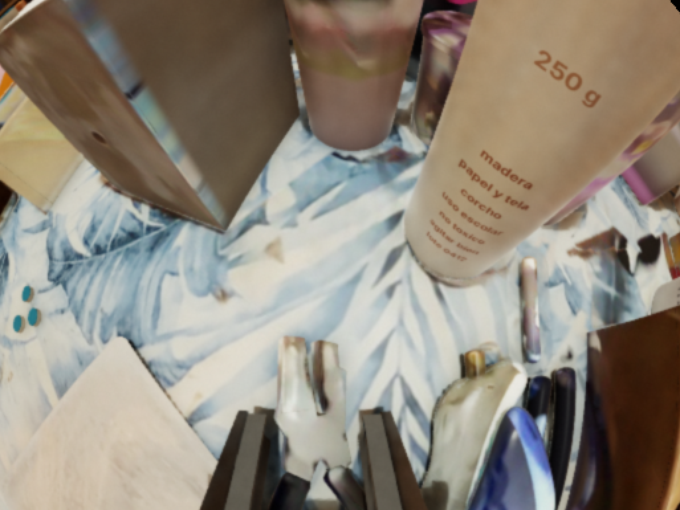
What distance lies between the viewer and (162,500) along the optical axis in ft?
0.361

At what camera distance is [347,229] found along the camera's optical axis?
0.171 meters

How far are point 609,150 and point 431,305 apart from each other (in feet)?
0.380

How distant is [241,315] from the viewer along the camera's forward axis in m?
0.153

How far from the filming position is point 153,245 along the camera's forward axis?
16.7cm

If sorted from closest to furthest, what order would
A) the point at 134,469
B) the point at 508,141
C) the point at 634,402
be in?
1. the point at 508,141
2. the point at 634,402
3. the point at 134,469

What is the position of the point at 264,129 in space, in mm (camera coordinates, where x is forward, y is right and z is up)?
(165, -42, 73)

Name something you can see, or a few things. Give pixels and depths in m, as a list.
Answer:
- black handled pliers [318, 439]: 0.118 m
- blue glass cutter [521, 490]: 0.094 m
- grey box [134, 36]: 0.062 m

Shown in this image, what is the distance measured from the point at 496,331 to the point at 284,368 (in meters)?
0.113

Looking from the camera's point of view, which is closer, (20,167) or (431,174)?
(431,174)

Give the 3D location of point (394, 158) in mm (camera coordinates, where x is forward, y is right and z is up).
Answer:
(190, 35, 62)

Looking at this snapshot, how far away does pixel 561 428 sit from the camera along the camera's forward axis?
0.389 feet

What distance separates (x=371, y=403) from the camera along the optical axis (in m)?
0.137

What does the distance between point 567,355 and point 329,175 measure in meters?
0.183

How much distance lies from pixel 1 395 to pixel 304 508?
0.260 m

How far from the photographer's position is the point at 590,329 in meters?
0.150

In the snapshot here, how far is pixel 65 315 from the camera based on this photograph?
14.9cm

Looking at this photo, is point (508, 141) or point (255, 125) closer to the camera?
point (508, 141)
